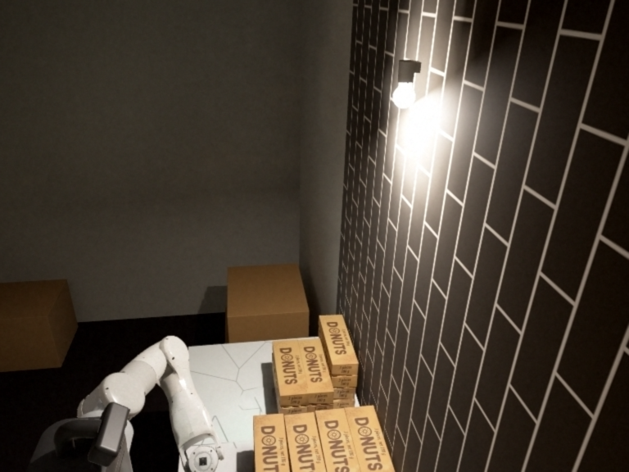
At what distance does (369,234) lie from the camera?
156.3 centimetres

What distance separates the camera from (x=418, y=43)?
3.553 ft

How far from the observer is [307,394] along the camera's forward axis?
65.03 inches

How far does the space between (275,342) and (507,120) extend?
1.33m

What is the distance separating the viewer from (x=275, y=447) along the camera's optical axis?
1459 millimetres

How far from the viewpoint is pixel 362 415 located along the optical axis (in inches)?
61.94

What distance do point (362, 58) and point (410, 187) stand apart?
569 mm

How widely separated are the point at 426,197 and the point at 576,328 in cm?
50.9

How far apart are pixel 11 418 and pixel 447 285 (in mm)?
2675

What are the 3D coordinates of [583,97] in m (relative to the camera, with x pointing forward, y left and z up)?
(0.585, -0.314, 0.162)

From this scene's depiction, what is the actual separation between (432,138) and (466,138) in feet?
0.50

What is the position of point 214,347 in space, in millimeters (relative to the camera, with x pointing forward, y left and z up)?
(2084, 417, -461)

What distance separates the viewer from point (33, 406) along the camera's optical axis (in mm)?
2757

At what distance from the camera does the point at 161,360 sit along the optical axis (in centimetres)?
140.1

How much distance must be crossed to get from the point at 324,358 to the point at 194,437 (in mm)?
581

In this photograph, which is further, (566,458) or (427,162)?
(427,162)

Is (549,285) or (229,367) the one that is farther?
(229,367)

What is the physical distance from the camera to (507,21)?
2.411ft

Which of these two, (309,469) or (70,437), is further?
(309,469)

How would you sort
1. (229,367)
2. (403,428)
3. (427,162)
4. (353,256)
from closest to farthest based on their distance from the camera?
(427,162), (403,428), (353,256), (229,367)

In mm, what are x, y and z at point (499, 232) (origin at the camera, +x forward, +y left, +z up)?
(790, -291, 6)

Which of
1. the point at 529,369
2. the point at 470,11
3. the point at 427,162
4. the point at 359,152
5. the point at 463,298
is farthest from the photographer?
the point at 359,152

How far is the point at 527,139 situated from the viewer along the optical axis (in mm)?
702
